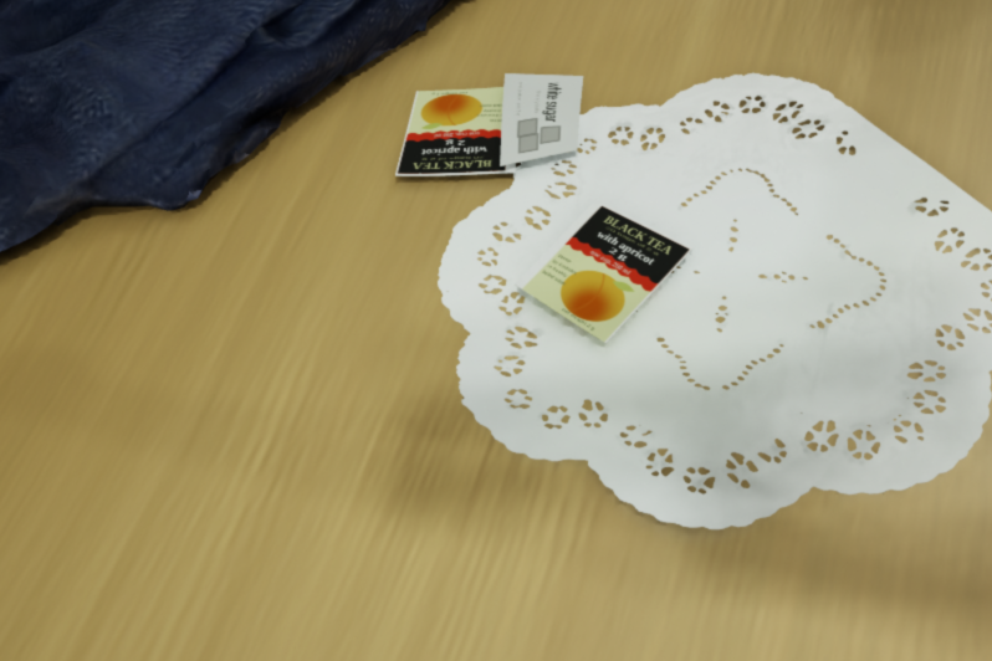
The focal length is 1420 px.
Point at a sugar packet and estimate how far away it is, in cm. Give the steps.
Location: (527, 118)
Edge pixels: (502, 119), (579, 122)
Span in pixels = sqrt((579 - 502)^2 + (122 - 119)^2) = 77 px
True span: about 3.7 cm
Distance = focal length * true span / span in pixels = 1420 * 3.7 / 77 = 68.2 cm
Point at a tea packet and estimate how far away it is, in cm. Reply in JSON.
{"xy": [584, 261], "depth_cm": 61.6}
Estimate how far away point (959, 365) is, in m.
0.556
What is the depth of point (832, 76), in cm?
68.0
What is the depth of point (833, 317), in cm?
58.2
